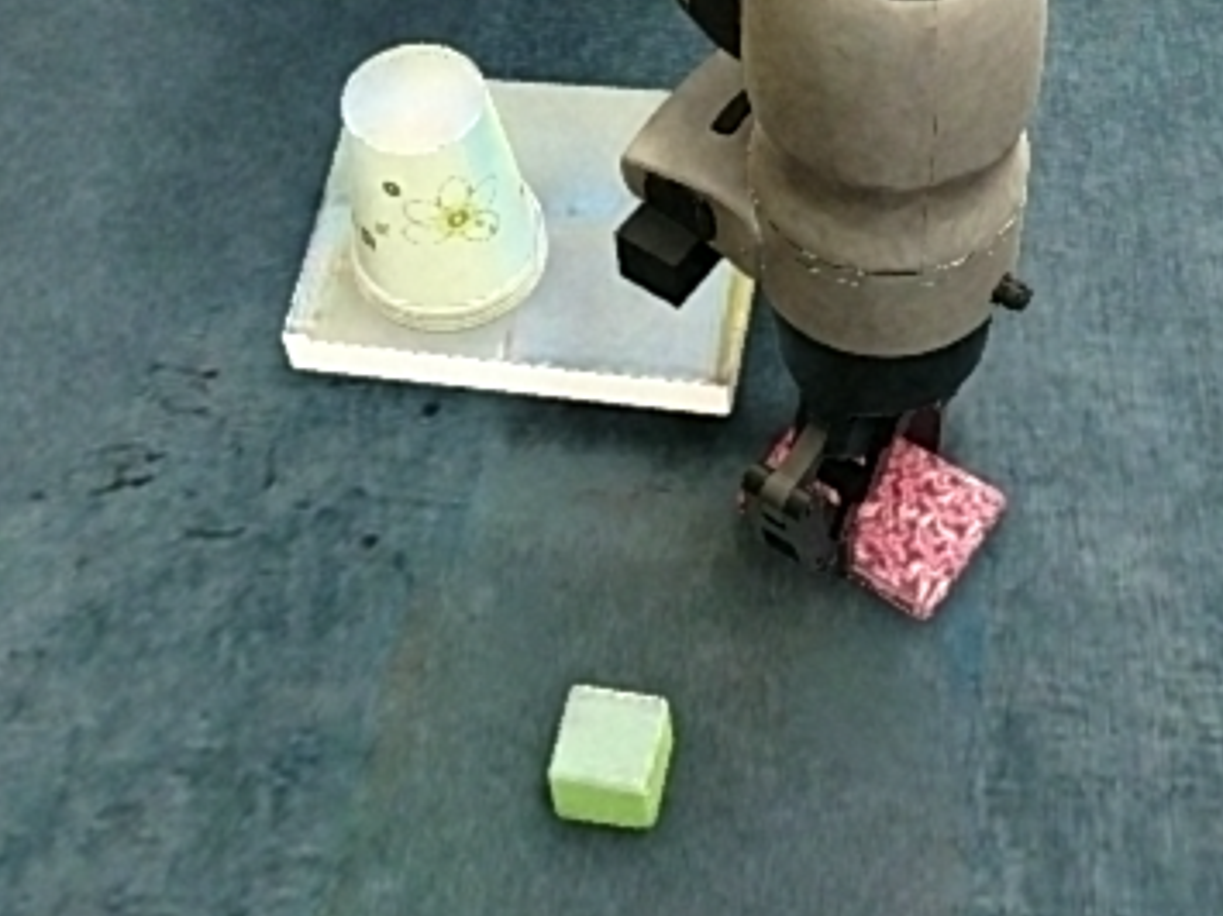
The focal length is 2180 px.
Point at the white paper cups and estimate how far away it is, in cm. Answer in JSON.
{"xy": [463, 204], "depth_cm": 83.2}
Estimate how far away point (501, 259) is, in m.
0.866
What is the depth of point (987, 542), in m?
0.855
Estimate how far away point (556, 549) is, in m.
0.849
